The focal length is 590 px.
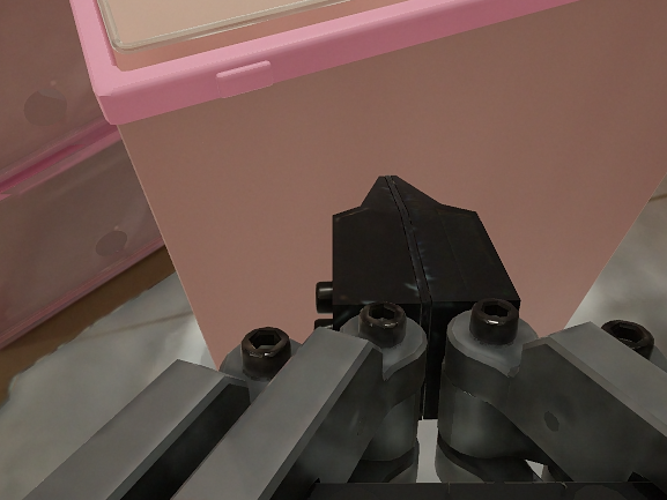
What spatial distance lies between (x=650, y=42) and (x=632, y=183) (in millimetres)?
82

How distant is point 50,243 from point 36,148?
0.223ft

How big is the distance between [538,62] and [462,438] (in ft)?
0.40

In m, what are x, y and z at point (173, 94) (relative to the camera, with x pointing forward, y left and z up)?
(0.120, 0.033, 0.032)

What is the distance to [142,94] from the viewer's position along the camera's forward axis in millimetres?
117

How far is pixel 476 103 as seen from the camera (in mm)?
162

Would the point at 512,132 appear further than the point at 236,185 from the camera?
Yes

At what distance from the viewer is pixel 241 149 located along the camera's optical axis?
0.14 metres

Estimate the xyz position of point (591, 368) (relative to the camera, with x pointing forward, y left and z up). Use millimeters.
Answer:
(50, -22, -10)

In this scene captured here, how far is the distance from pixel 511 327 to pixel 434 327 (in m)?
0.01

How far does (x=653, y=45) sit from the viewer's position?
0.568 ft

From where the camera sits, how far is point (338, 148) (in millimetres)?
154

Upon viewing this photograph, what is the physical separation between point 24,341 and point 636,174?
38.8 cm

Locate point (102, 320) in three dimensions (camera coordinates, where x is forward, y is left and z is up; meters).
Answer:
(0.418, 0.165, -0.050)

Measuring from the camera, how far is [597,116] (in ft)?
0.63

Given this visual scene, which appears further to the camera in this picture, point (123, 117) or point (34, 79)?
point (34, 79)

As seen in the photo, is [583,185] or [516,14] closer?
[516,14]

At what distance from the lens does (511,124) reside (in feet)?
0.58

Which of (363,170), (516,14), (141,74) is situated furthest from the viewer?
(363,170)

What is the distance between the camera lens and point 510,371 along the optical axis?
0.198ft

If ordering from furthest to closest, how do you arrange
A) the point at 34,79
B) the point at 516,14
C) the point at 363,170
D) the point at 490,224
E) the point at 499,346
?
the point at 34,79, the point at 490,224, the point at 363,170, the point at 516,14, the point at 499,346

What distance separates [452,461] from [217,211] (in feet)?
0.33

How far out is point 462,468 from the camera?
0.07 meters
